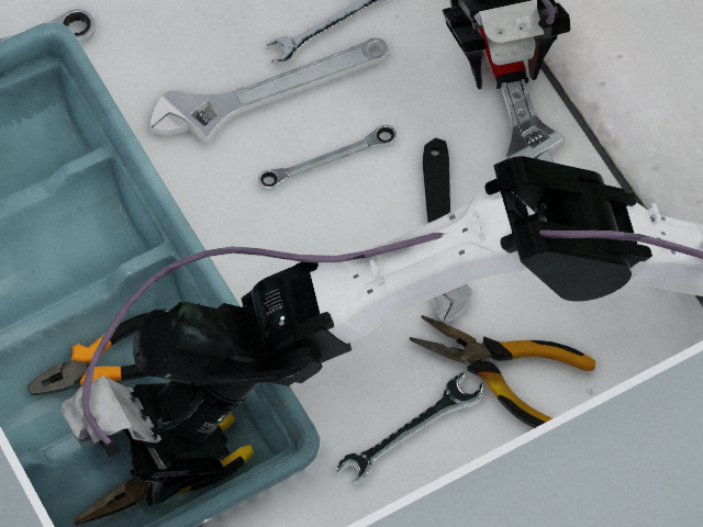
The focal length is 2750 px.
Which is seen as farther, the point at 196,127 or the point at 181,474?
the point at 196,127

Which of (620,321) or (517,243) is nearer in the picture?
(517,243)

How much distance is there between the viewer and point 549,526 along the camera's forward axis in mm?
1661

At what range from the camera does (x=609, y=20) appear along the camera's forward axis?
2717mm

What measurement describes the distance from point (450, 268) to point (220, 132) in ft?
1.581

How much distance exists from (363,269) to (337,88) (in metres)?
0.450

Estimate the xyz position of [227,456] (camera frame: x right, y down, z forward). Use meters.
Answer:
(-0.111, 0.173, 2.478)

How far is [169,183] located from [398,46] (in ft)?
0.883

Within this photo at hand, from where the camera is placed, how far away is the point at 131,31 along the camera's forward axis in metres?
2.710

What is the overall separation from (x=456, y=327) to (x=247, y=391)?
28.9 cm

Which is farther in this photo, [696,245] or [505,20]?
[505,20]

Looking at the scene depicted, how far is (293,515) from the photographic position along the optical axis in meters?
2.476

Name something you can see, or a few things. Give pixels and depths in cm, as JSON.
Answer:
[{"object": "silver open end wrench", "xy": [450, 396], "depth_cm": 252.3}, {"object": "small silver ratchet ring wrench", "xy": [282, 172], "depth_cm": 263.0}, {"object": "yellow long nose pliers", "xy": [529, 416], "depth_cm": 250.7}, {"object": "silver adjustable wrench", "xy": [185, 116], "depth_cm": 264.8}]

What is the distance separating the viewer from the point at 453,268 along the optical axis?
2.243 m

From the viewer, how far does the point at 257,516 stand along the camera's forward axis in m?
2.475

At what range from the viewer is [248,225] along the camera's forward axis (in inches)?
102.81

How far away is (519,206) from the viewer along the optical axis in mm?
2250

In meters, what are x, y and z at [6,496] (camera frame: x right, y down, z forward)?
(-0.202, 0.136, 1.610)
